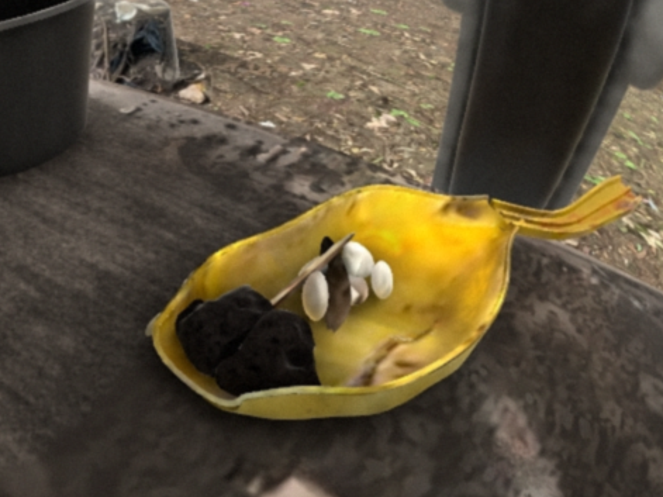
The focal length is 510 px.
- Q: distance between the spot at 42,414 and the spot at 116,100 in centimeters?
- 23.5 centimeters
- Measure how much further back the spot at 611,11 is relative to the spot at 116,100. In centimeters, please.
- 10.3 centimeters
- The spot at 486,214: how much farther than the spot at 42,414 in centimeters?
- 8.0 centimeters
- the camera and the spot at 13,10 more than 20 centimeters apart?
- Yes
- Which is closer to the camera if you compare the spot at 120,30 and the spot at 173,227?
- The spot at 173,227
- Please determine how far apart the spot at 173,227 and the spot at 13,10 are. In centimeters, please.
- 20.4 centimeters
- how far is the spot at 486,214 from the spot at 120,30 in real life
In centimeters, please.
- 173.5 centimeters
